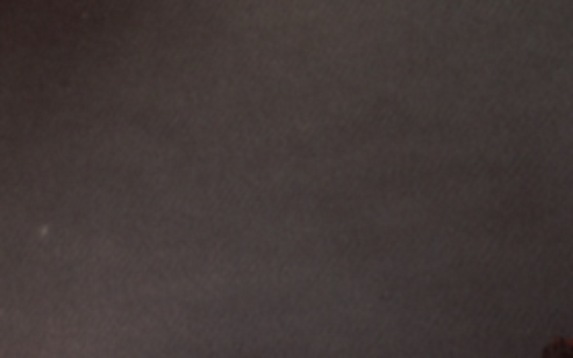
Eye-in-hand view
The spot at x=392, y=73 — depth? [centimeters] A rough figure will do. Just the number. 19
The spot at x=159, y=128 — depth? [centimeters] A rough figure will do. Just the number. 19
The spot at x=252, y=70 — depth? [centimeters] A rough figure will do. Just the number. 19
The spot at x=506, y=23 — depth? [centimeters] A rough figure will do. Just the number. 19
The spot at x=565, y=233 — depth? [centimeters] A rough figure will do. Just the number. 18
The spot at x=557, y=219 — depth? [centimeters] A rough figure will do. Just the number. 18
